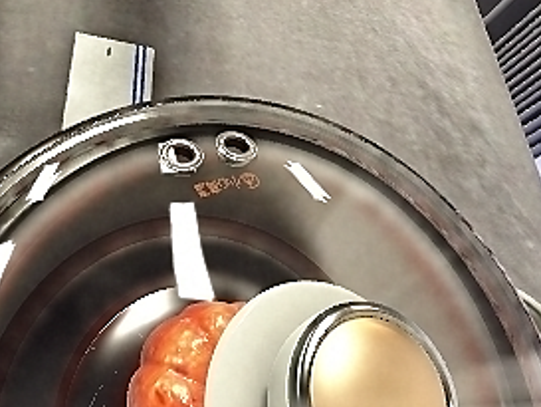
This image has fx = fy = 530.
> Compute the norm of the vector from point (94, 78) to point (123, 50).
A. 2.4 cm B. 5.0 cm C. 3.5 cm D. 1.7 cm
C.
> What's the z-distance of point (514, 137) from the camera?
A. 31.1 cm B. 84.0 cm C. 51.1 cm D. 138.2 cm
C.
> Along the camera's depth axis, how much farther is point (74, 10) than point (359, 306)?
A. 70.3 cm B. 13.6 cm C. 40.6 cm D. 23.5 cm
D.
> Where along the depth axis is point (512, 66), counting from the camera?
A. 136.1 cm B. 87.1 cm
A.
